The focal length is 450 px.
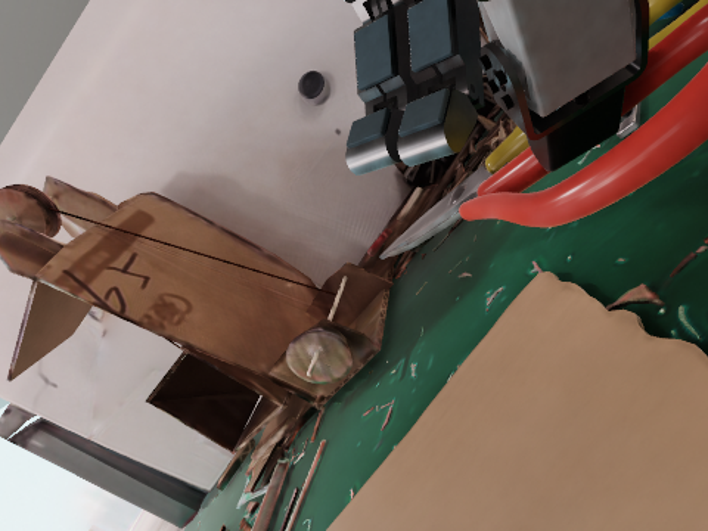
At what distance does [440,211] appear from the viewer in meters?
0.243

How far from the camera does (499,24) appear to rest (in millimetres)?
103

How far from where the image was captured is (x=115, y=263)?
0.417m

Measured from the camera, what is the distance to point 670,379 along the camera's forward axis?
12.4 cm

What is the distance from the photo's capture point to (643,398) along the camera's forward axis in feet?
0.421

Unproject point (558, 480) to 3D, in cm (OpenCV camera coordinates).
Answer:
(6.4, 6.8, 13.8)

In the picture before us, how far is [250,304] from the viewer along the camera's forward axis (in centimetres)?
47.3

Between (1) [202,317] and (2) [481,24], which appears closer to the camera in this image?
(1) [202,317]

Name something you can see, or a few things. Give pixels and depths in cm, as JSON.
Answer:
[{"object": "brown cardboard model", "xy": [202, 291], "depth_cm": 45.0}, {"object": "long thin strip", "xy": [264, 524], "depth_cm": 36.9}]

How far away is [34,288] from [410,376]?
297 mm

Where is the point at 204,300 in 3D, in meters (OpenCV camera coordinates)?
(-0.138, 0.032, 0.441)

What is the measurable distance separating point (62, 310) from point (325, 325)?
0.270 metres

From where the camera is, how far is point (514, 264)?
10.62 inches

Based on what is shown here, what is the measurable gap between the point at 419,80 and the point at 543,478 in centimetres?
17.2

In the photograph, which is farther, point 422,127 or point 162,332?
point 162,332

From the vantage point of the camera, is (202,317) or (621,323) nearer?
(621,323)

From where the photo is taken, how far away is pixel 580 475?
132 millimetres

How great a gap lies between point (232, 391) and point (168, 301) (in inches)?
7.37
